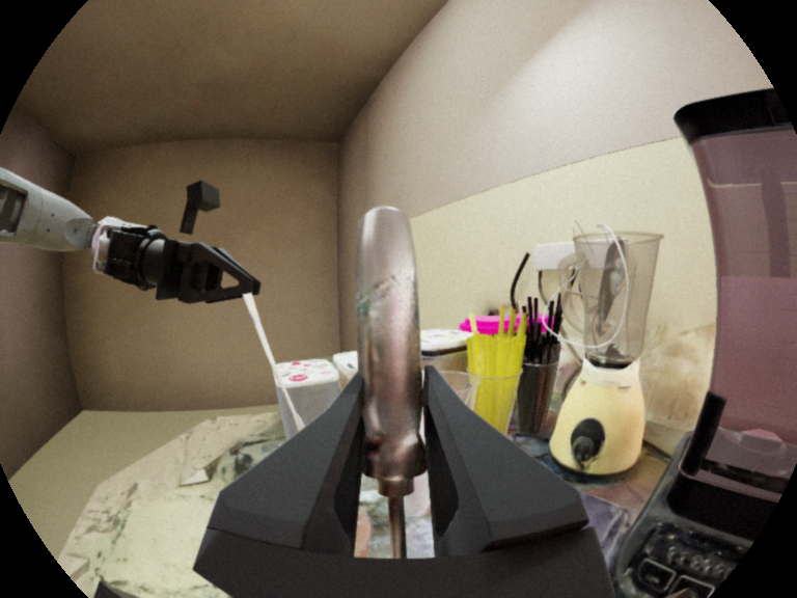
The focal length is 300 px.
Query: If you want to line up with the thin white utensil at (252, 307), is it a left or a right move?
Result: left
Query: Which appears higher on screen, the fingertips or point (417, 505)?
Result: the fingertips
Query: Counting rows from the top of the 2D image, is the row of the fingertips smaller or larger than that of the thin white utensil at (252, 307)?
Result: larger
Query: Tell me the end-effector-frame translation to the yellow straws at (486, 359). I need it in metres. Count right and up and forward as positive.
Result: (+0.139, -0.217, +0.259)
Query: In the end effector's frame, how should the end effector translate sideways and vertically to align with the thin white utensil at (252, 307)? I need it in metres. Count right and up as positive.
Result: (-0.158, -0.071)
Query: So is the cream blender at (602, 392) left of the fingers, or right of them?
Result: right
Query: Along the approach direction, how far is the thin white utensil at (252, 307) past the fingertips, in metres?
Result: 0.173
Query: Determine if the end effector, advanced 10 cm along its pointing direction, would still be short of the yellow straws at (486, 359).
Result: yep
